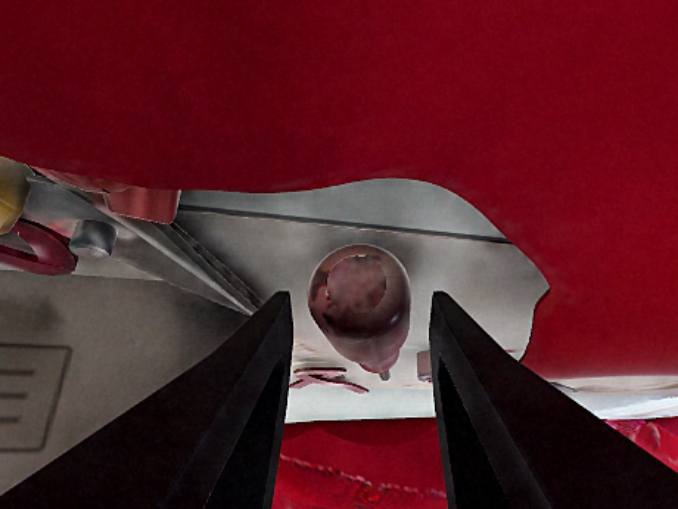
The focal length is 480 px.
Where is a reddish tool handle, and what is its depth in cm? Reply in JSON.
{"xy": [363, 288], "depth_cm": 9.5}
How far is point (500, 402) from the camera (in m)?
0.065
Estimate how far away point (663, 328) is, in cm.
9.5
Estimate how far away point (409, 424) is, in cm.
37.2
